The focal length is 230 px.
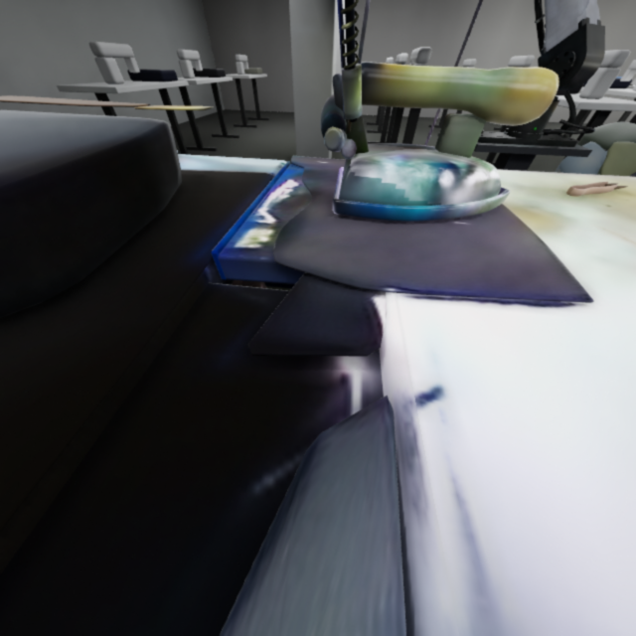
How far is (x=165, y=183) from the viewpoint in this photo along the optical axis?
0.280 meters

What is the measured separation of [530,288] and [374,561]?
0.217 meters

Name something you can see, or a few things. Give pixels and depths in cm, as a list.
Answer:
- small brown thread snips (604, 188): 33.7 cm
- dark grey iron rest mat (433, 257): 21.7 cm
- dark flat panel (312, 314): 17.3 cm
- grey cloth (350, 523): 9.1 cm

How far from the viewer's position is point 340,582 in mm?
80

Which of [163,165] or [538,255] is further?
[163,165]

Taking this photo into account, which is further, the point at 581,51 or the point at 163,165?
the point at 581,51

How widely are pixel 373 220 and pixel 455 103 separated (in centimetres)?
12.7

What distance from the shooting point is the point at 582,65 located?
0.388m

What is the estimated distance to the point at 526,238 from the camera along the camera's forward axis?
0.243 m

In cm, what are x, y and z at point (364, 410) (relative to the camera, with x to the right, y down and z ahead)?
(2.5, 5.0, 12.5)

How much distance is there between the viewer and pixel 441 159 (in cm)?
24.6

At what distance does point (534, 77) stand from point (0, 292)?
1.490 feet

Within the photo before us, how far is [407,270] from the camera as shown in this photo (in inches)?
7.97

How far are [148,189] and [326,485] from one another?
31.5 centimetres

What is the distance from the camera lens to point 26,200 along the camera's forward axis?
0.469 ft

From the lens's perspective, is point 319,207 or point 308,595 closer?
point 308,595

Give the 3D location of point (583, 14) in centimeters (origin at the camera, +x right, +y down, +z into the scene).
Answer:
(43.0, -49.1, 37.3)

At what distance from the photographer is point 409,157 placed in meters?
0.245
